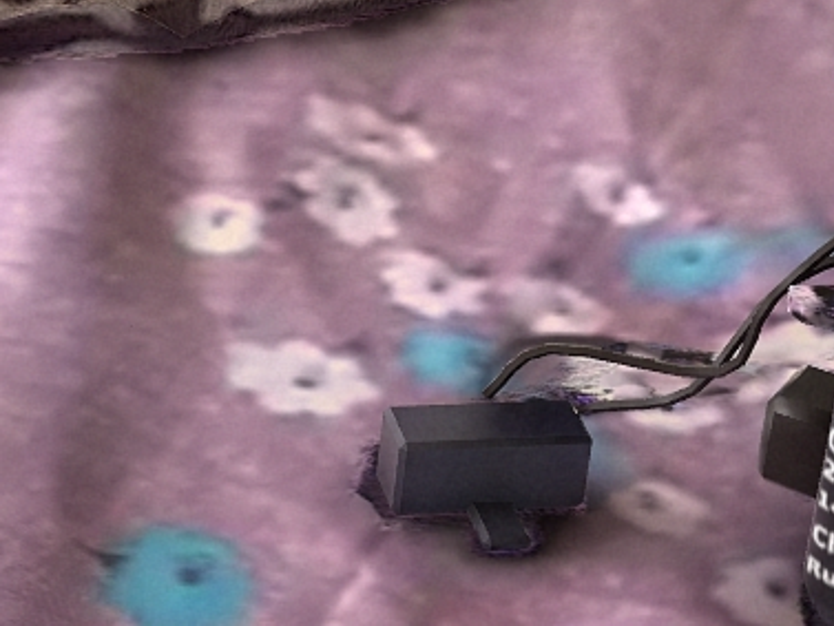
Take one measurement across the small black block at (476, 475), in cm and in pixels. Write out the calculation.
Physical size ≈ 3.3 cm
Opposite edges: (378, 475), (586, 475)
Apparent size = 586 - 378 = 208 px
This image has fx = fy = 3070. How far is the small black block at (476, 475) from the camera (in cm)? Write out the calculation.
Distance = focal length × physical size / apparent size = 3070 × 3.3 / 208 = 48.7 cm
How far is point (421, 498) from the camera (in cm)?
48.7
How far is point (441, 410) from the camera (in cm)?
49.3
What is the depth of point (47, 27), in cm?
62.2
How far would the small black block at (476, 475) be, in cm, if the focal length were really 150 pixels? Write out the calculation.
Distance = focal length × physical size / apparent size = 150 × 3.3 / 208 = 2.4 cm
